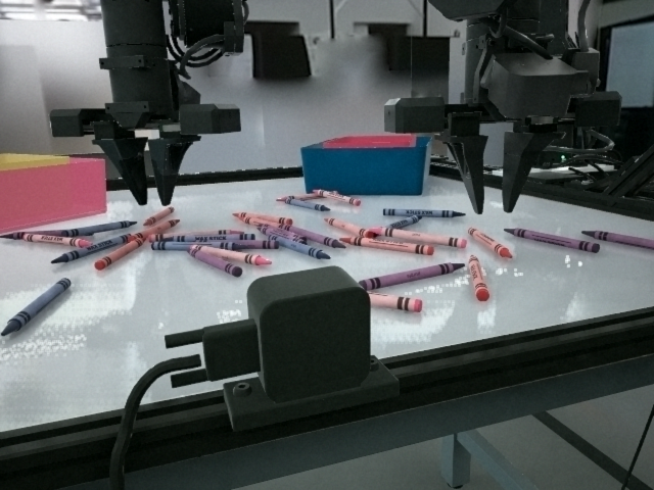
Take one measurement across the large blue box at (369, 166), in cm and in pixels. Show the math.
True size ≈ 19.4 cm
Edge pixels: (302, 166), (430, 166)
Apparent size = 430 - 302 = 128 px
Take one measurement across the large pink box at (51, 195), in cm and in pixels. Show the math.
True size ≈ 6.8 cm
Edge pixels: (46, 166), (57, 222)
Apparent size = sqrt((57 - 46)^2 + (222 - 166)^2) = 57 px
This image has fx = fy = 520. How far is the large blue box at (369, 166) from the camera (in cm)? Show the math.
Distance from the camera = focal length * true size / apparent size = 520 * 19.4 / 128 = 78.8 cm
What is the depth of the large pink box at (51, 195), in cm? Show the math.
Distance from the camera = focal length * true size / apparent size = 520 * 6.8 / 57 = 62.0 cm
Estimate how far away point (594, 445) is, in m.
1.387
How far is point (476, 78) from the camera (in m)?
0.408
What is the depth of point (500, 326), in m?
0.296
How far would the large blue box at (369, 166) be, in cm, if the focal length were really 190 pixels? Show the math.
Distance from the camera = focal length * true size / apparent size = 190 * 19.4 / 128 = 28.8 cm
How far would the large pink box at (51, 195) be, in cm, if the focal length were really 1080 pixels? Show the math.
Distance from the camera = focal length * true size / apparent size = 1080 * 6.8 / 57 = 128.8 cm
